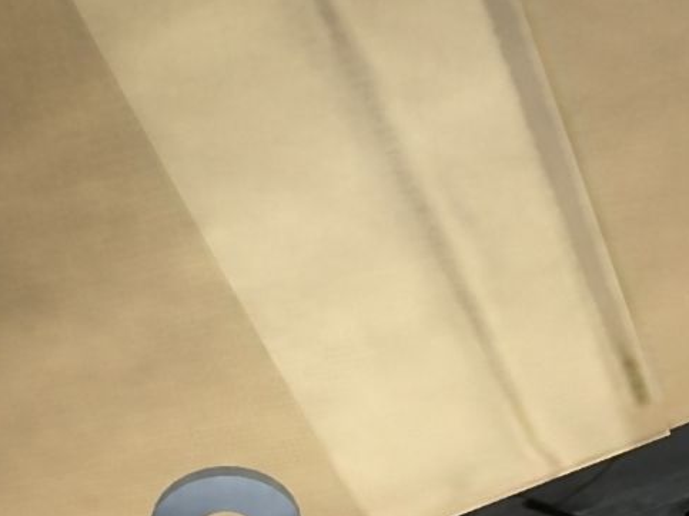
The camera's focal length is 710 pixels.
**Question:** Need to know how much deeper point <661, 388> is than the washer at <203, 502>.
**Answer:** around 102 mm

**Question:** Does point <22, 233> lie farther from the camera than point <251, 476>?
**Answer:** yes

**Question:** Point <216, 311> — depth?
**Answer:** around 155 mm

**Question:** Range to point <368, 12>?
**Answer:** around 135 mm

**Question:** In this picture, how far from the camera is point <111, 292>?
**Answer:** around 148 mm

**Question:** Tell me if point <254, 17> is beyond 240 mm from the camera.
**Answer:** no

**Question:** What is the Euclidean distance between the washer at <203, 502> and point <111, 292>?
**Answer:** around 75 mm

